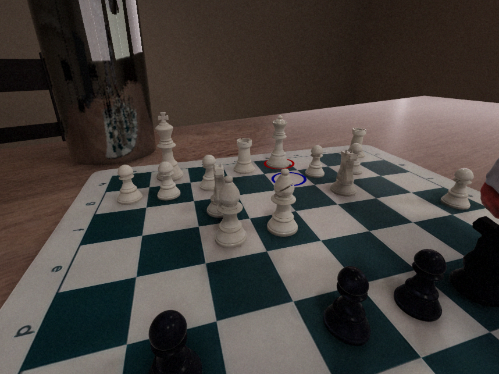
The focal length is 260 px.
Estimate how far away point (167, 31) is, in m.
1.69
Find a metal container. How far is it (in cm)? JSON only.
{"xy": [76, 38], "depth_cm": 25.5}
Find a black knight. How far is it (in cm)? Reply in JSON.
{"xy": [488, 289], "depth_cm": 12.7}
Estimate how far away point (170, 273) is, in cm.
14.6
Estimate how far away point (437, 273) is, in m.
0.11
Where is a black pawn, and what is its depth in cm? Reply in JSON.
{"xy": [341, 324], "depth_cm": 11.1}
